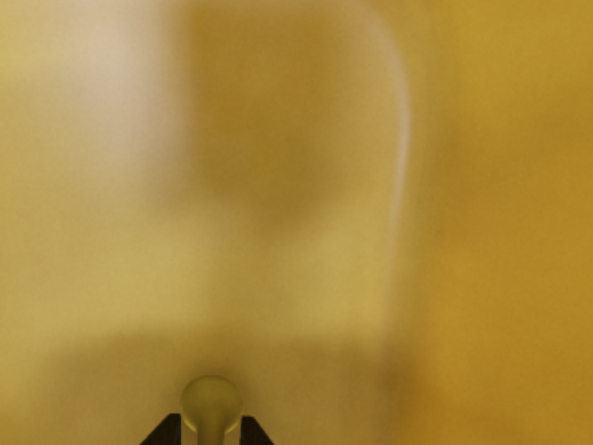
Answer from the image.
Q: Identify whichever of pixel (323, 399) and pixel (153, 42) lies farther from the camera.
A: pixel (323, 399)
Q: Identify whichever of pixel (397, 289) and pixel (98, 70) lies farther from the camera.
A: pixel (397, 289)
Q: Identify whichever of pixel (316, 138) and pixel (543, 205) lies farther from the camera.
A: pixel (316, 138)
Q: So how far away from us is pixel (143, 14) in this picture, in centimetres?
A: approximately 9.3 cm
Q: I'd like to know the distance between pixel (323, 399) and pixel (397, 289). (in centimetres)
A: approximately 3.7 cm
